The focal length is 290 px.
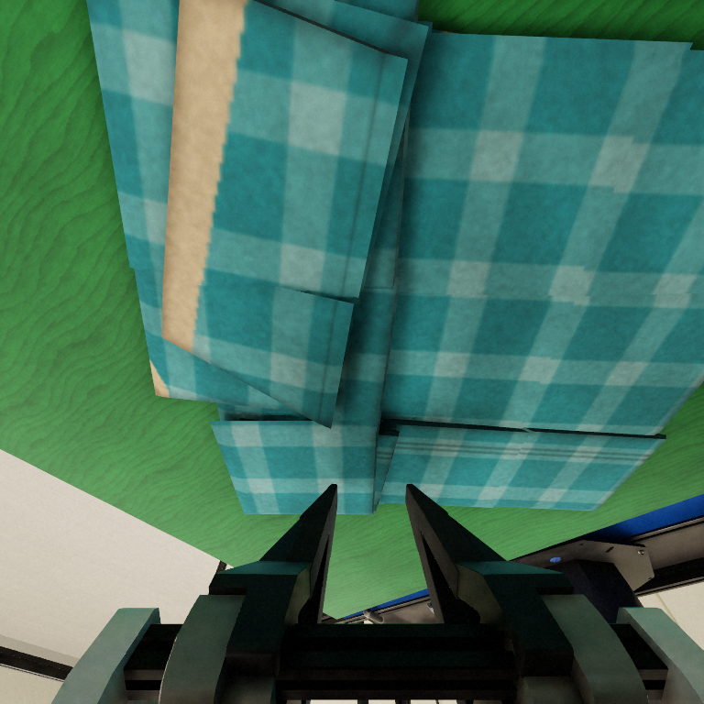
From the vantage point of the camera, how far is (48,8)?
0.084m

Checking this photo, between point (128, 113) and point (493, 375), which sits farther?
point (493, 375)

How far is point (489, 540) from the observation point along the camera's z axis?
225 mm

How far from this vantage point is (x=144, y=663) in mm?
69

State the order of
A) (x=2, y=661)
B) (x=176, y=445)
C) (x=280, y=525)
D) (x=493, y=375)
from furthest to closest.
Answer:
(x=2, y=661), (x=280, y=525), (x=176, y=445), (x=493, y=375)

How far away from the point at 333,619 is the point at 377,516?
0.417 metres

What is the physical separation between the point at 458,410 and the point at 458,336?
1.72 inches

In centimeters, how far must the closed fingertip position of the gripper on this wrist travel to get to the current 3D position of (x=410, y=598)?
40.7

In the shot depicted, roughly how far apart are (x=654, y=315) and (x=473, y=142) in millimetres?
102

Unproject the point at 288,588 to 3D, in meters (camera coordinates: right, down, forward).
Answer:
(-0.017, 0.063, 0.076)

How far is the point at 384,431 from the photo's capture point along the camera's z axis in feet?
0.484

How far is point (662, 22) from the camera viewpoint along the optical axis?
8.6 centimetres

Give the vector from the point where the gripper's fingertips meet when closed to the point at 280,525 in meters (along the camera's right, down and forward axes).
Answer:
(-0.064, 0.050, 0.058)

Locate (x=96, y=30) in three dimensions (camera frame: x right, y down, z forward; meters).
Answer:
(-0.068, -0.086, 0.076)

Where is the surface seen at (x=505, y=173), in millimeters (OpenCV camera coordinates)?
(52, -60, 96)

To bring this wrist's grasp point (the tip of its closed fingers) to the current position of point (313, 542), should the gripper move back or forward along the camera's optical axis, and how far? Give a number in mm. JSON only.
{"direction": "back", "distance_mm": 48}

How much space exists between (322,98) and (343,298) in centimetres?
5.4

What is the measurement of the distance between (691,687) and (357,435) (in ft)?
0.363

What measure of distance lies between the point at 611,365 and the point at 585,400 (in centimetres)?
2.1

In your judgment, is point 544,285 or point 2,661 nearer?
point 544,285

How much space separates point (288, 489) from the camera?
0.537 ft

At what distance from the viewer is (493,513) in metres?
0.208

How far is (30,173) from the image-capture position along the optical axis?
104mm

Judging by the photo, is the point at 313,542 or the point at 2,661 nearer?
the point at 313,542

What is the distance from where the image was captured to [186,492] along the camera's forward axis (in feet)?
0.635

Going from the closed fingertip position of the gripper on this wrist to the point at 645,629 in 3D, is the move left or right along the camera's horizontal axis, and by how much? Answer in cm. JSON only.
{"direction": "right", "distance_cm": 6.6}

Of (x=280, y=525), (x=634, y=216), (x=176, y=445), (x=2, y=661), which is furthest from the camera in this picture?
(x=2, y=661)
